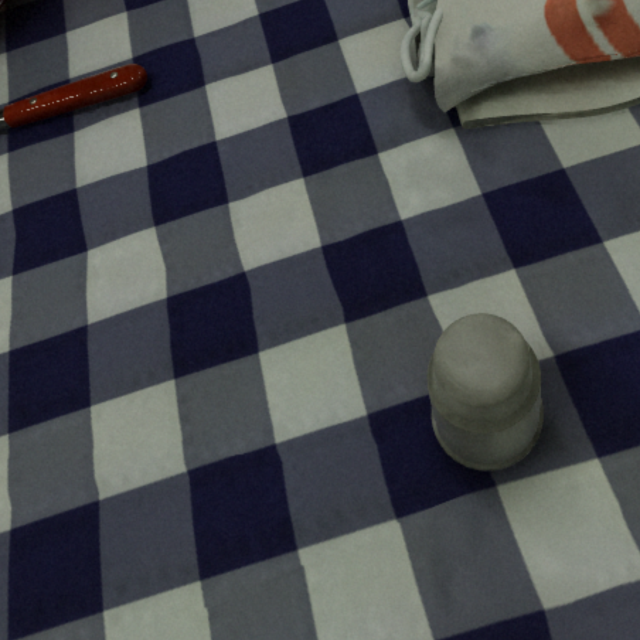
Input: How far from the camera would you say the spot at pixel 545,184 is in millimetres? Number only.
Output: 309
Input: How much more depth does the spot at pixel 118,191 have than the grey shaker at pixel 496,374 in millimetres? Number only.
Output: 169
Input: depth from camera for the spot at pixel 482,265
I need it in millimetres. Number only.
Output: 301
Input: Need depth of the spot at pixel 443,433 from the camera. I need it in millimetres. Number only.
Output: 252
